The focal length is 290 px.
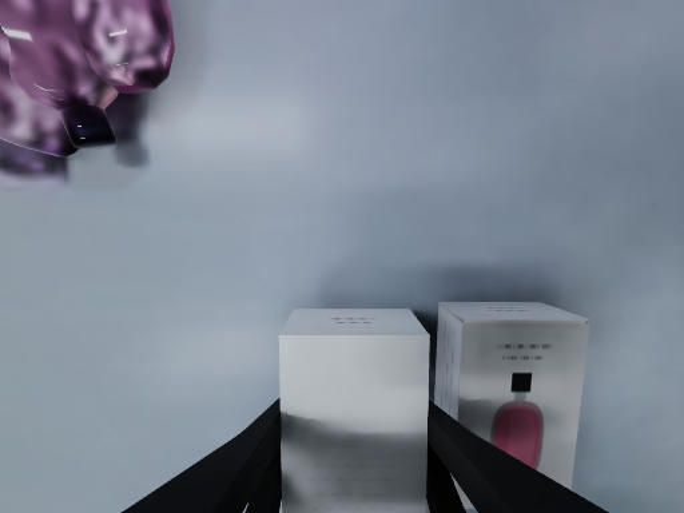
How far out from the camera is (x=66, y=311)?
139 mm

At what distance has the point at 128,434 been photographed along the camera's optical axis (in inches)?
5.78

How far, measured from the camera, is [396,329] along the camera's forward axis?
3.82 inches

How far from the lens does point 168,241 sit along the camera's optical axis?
5.29 inches

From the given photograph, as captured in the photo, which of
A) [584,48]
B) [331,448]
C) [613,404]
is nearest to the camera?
[331,448]

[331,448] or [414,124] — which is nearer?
[331,448]

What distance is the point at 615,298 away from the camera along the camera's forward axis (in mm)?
137

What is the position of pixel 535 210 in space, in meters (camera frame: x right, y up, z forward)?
(0.087, 0.021, 0.132)

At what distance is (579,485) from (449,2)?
23.6 centimetres

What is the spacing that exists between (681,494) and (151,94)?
32.0cm

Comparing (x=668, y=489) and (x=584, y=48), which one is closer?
(x=584, y=48)

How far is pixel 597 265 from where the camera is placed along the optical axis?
0.444 ft

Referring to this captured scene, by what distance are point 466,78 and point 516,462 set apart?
0.447ft

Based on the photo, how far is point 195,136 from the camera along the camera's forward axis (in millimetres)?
129

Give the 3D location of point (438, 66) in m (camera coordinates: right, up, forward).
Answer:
(0.041, 0.081, 0.125)

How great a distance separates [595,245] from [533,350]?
64 millimetres

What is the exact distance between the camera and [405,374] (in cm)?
9.3
